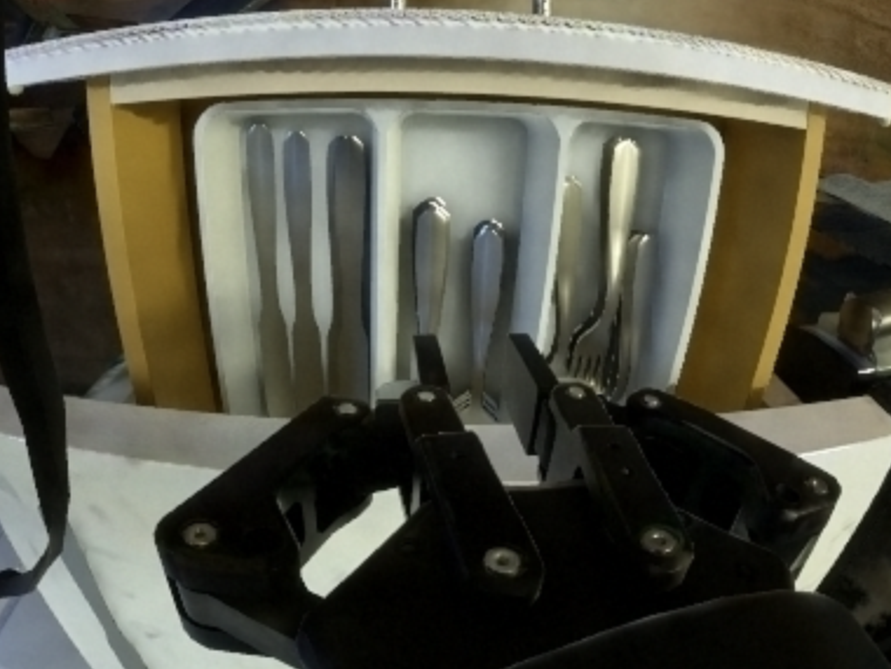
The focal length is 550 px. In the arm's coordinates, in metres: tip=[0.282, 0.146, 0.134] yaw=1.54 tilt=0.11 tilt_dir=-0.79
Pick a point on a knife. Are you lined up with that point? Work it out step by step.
Knife: pixel (355, 205)
Where the gripper would land: (444, 230)
Offset right in the picture ≈ -0.052 m
Offset up in the picture ≈ 0.009 m
Picture right, in the arm's axes = (cos(yaw), sin(yaw)) = (cos(1.54), sin(1.54)) = (0.031, 1.000)
Picture up, in the arm's axes = (-sin(yaw), cos(yaw)) = (-1.000, 0.031)
Move = offset right × picture right + offset up × picture up = -0.052 × (0.031, 1.000) + 0.009 × (-1.000, 0.031) = (-0.011, -0.052) m
Target = tip + move = (0.282, 0.146) + (-0.011, -0.052) = (0.271, 0.094) m
Distance to move = √((-0.011)² + (-0.052)²) = 0.053 m
Lined up (within 0.02 m)? 0.053 ≥ 0.02, so no
